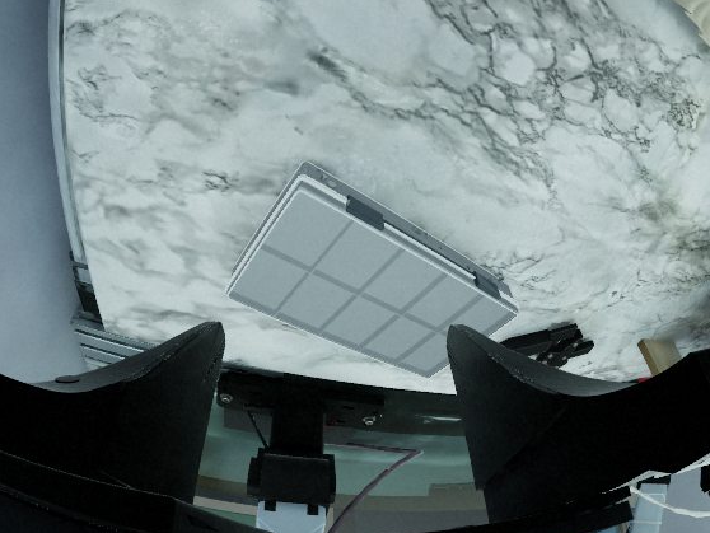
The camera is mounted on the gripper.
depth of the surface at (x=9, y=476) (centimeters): 2.4
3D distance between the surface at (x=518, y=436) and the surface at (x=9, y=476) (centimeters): 9.8
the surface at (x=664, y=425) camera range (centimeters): 4.0
